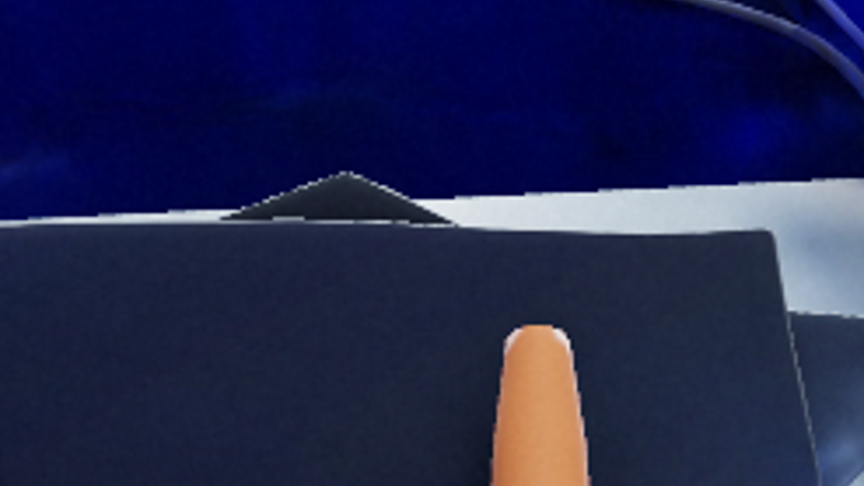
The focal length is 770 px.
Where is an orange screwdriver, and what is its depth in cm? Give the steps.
Location: (533, 414)
Edges: (493, 465), (587, 465)
Apparent size = 587 − 493 = 94 px
Physical size ≈ 1.6 cm
Depth = focal length × physical size ÷ apparent size = 770 × 1.6 ÷ 94 = 13.1 cm
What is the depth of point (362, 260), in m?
0.19
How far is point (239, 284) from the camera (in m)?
0.18
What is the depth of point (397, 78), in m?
0.58
